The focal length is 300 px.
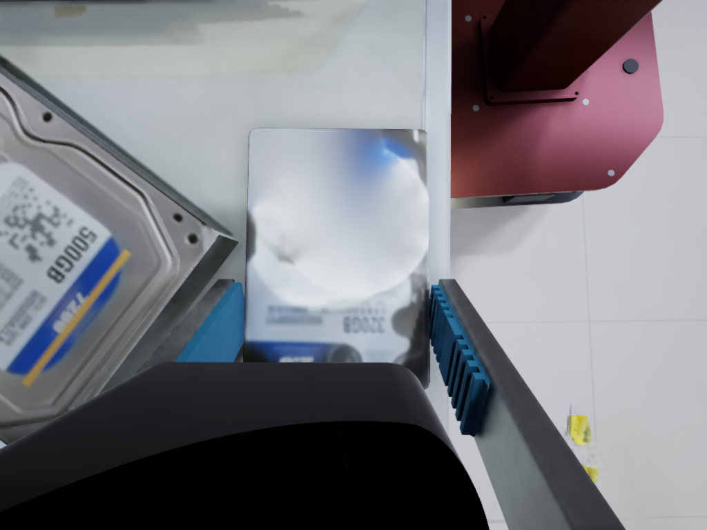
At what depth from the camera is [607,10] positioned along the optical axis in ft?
1.283

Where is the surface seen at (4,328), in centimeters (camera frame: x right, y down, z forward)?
(-12.5, 2.3, 10.8)

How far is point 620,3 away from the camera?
38.3cm

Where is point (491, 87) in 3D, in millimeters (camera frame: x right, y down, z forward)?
(255, -328, 557)

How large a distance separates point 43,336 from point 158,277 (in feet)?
0.149

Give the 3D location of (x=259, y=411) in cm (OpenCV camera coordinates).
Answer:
(-0.5, 0.8, 1.7)

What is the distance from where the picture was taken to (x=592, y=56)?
0.475 m

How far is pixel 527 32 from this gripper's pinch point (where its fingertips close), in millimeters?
565

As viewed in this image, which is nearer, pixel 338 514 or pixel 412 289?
pixel 338 514

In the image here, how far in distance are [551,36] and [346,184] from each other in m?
0.516

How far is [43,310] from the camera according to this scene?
0.356 feet

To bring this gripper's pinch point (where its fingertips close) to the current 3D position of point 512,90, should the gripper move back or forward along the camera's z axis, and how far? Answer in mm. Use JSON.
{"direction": "forward", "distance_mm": 434}

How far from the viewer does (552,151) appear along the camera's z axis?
562 millimetres

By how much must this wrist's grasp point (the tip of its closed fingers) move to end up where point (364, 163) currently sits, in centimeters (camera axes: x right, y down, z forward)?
(1.1, -5.5, 0.1)

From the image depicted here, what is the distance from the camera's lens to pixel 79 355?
0.353ft

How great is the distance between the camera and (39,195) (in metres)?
0.111

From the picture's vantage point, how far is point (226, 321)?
98 millimetres

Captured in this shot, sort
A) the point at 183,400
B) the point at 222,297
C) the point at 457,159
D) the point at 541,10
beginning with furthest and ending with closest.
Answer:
the point at 457,159 → the point at 541,10 → the point at 222,297 → the point at 183,400

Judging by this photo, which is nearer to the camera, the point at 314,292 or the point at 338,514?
the point at 338,514

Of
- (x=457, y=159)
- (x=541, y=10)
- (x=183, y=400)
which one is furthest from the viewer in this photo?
(x=457, y=159)

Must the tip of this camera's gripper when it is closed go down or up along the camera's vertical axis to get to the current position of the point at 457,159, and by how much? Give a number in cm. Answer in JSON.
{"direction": "up", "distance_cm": 21.2}

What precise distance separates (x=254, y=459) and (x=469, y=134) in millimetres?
639

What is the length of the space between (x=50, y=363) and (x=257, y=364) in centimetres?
13.3

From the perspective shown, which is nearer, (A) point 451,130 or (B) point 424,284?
(B) point 424,284

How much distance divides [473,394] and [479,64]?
680 mm

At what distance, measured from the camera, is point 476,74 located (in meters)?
0.571

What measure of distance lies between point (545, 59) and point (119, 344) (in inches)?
25.15
